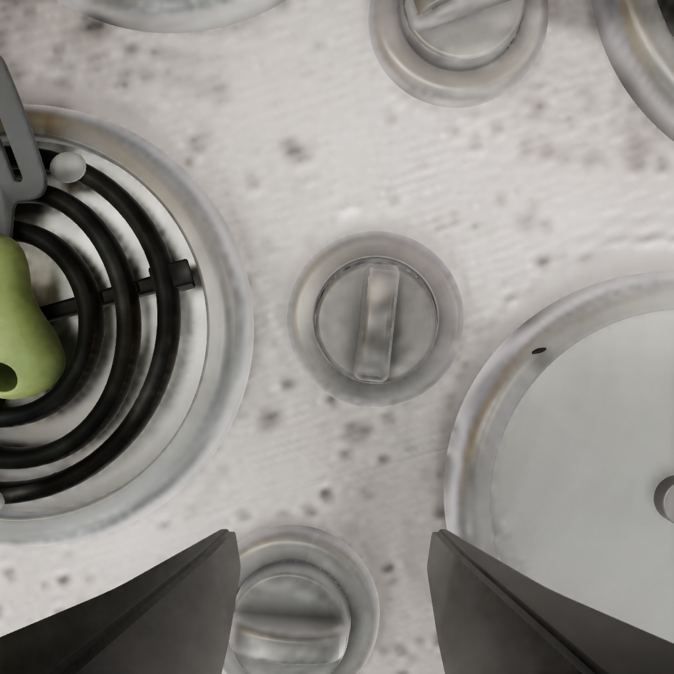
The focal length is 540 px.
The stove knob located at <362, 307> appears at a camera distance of one hundred forty-eight millimetres.
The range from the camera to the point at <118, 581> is one hundred sixty-nine millimetres.
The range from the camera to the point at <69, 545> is one hundred sixty-nine millimetres.
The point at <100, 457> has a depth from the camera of one hundred forty-nine millimetres.
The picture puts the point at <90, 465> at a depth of one hundred forty-nine millimetres.
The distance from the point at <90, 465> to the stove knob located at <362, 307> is eighty-seven millimetres.
